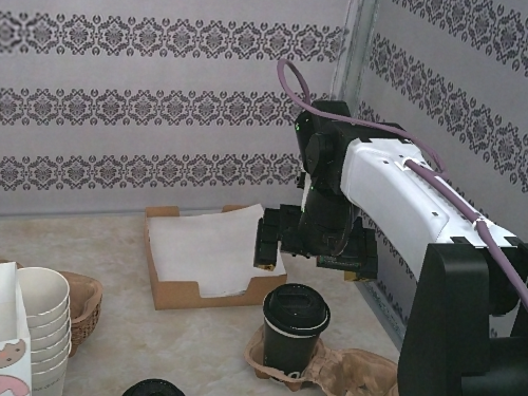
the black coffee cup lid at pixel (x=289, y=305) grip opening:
92 mm
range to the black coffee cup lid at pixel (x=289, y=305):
861 mm
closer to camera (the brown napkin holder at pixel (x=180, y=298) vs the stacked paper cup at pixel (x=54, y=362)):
The stacked paper cup
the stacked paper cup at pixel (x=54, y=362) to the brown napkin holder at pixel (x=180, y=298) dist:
293 mm
